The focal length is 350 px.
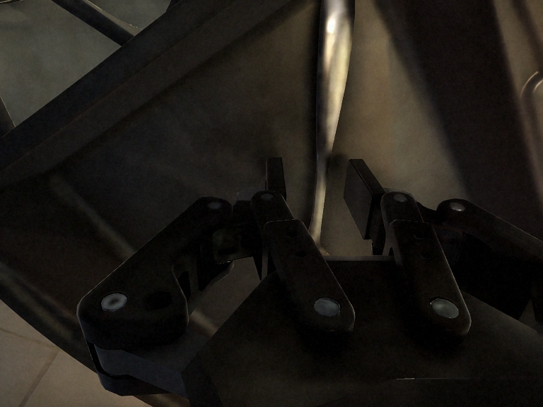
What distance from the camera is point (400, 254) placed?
9.3 cm

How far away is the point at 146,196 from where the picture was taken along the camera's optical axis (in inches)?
7.24

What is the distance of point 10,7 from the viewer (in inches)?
7.20

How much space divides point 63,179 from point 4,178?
0.131 feet

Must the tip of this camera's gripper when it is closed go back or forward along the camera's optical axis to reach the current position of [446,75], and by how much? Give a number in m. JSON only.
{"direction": "back", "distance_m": 0.025}

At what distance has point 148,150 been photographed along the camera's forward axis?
0.567ft

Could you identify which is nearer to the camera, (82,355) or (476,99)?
(476,99)

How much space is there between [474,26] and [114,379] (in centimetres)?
15.1

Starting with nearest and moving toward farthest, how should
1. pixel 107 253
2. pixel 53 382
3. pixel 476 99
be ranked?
pixel 476 99 < pixel 107 253 < pixel 53 382

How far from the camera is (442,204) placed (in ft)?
0.404

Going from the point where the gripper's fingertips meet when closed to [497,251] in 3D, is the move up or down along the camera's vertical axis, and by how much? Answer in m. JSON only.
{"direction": "down", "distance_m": 0.028}

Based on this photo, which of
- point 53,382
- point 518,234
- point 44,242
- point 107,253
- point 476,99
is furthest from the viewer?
point 53,382

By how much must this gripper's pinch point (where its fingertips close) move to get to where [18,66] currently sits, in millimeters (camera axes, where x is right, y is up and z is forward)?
(-166, 65, 33)

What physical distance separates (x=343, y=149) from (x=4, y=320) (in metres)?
0.270

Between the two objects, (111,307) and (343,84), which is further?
(343,84)

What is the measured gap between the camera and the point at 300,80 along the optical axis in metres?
0.161

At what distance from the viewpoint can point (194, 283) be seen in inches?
4.26

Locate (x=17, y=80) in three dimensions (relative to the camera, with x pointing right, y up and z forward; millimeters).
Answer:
(-149, 73, 207)

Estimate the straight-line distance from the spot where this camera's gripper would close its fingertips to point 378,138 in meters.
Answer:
0.039

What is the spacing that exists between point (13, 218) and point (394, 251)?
0.159 metres

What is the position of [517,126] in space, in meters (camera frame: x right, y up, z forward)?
(0.092, 0.029, 0.132)

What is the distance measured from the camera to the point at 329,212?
19.6cm

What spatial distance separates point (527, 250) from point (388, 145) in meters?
0.091

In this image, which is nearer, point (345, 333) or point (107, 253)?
point (345, 333)

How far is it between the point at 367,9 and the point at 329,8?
1.9 centimetres

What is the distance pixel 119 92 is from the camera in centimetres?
12.1

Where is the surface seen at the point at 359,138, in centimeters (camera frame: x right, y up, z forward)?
(4.4, 3.3, 17.6)
